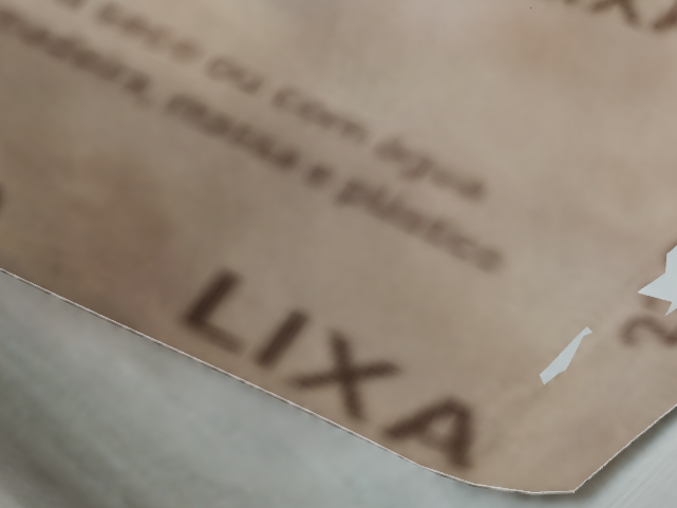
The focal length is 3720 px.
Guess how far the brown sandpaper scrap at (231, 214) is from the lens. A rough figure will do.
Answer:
51 cm
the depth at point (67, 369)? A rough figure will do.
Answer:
50 cm
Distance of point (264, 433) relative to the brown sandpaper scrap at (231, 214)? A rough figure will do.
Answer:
3 cm
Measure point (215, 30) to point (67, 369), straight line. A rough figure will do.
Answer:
6 cm
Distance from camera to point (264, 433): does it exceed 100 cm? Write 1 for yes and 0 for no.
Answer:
0
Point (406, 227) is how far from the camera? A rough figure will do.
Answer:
51 cm
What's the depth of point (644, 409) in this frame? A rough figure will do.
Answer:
49 cm
